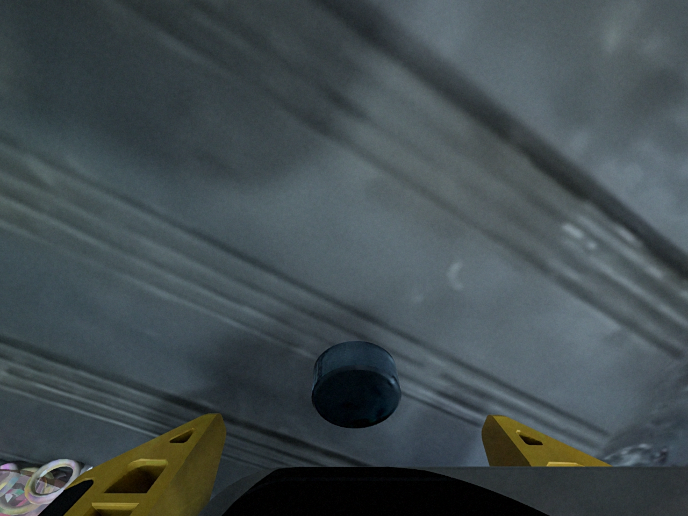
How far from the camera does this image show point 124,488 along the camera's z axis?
0.265ft

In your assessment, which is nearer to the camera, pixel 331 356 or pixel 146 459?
pixel 146 459

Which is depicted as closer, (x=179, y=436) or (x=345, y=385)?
(x=179, y=436)

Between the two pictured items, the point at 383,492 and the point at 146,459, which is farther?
the point at 146,459

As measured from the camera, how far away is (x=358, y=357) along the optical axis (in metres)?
0.114

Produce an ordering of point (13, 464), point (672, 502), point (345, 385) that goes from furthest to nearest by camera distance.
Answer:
point (13, 464) → point (345, 385) → point (672, 502)

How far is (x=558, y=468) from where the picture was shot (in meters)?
0.014

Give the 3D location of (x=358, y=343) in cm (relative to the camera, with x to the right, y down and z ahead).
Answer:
(0.6, 3.5, 12.0)

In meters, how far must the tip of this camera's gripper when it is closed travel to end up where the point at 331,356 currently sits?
0.024

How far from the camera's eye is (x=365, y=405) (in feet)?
0.388

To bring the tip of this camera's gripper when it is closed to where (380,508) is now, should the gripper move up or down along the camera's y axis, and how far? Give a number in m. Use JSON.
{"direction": "up", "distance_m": 0.046}

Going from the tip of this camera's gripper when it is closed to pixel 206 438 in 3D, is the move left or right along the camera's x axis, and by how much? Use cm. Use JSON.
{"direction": "left", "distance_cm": 4.7}

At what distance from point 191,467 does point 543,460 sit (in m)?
0.101

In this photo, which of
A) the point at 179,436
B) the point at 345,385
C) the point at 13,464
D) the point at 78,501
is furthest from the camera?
the point at 13,464

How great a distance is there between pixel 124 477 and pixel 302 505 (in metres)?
0.099

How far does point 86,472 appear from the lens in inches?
3.12

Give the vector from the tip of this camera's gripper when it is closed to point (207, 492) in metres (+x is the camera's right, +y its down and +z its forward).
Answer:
(-0.048, 0.018, -0.009)

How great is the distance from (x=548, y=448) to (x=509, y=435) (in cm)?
1.0

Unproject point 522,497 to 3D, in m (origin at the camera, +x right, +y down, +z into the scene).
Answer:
(0.008, 0.010, 0.013)

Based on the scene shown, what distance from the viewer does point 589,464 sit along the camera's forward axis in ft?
0.268

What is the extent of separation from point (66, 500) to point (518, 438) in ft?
0.402

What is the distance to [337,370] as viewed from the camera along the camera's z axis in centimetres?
11.1

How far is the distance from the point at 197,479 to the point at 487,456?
0.319 ft

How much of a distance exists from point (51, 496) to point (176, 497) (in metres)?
0.120

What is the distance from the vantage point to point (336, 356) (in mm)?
117

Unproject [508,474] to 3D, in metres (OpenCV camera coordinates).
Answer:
(0.008, 0.010, 0.014)

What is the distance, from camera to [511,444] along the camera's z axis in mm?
90
